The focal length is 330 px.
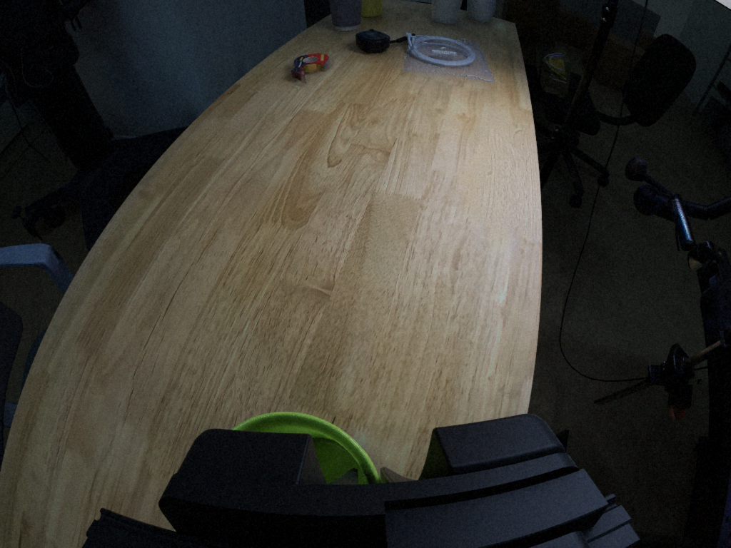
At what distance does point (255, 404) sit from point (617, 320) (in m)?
1.305

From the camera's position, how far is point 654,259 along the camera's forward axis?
112.7 centimetres

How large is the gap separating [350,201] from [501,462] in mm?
314

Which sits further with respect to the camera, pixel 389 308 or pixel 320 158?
pixel 320 158

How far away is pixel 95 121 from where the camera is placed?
1110mm

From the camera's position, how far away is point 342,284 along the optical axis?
286mm

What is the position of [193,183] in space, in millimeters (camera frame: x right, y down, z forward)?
(-213, -112, 355)

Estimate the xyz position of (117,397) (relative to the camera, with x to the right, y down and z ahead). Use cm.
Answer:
(-23.2, 11.6, 22.8)

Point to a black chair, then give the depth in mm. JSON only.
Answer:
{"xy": [663, 61], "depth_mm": 720}

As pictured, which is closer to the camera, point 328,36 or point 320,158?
point 320,158

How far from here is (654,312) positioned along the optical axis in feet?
3.268

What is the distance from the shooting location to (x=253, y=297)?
27.9cm

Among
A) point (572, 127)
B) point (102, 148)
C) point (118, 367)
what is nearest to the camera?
point (118, 367)

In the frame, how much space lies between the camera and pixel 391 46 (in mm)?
548

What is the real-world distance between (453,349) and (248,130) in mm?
383

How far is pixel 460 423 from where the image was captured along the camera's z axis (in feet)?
0.742

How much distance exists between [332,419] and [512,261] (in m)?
0.220

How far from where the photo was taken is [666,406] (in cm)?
80.2
